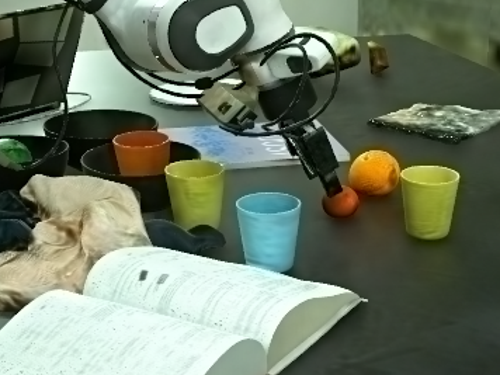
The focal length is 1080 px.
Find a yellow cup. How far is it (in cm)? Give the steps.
Location: (198, 187)
Opposite edges: (170, 194), (223, 194)
Apparent size = 223 − 170 = 53 px
Actual size ≈ 6.7 cm
Depth = focal length × actual size ÷ apparent size = 1080 × 6.7 ÷ 53 = 136.5 cm
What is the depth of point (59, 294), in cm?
110.4
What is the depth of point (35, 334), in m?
1.048
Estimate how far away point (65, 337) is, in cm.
103.8
